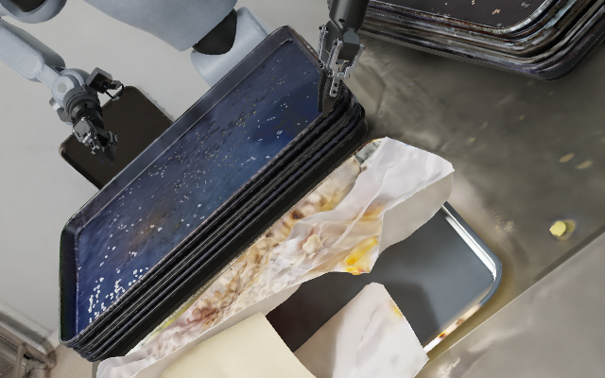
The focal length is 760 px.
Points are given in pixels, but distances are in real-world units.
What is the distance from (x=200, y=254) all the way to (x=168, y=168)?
0.303m

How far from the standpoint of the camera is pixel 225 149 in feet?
4.286

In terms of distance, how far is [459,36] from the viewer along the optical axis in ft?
3.322

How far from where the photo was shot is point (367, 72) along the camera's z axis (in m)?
1.278

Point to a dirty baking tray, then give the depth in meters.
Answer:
(213, 167), 1.293 meters

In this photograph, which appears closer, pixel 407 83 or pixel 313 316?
pixel 313 316

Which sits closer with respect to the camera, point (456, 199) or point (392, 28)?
point (456, 199)

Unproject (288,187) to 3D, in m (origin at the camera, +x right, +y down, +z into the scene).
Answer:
(-0.021, -0.002, 1.144)

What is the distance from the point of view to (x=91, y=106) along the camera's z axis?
1614 mm

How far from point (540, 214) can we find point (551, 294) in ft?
0.352

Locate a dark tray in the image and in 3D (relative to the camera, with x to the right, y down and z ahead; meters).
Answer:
[529,60], at (0.272, -0.153, 0.914)

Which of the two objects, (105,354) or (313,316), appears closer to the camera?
(313,316)

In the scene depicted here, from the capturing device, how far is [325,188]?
110.4 cm

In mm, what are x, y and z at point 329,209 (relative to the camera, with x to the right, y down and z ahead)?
(38, 29, 1082)

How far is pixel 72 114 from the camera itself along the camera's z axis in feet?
5.287

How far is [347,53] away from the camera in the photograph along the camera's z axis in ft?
3.363

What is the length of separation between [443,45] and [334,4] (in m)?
0.173

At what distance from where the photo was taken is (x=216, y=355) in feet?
2.627

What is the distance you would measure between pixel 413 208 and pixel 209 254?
0.455 m
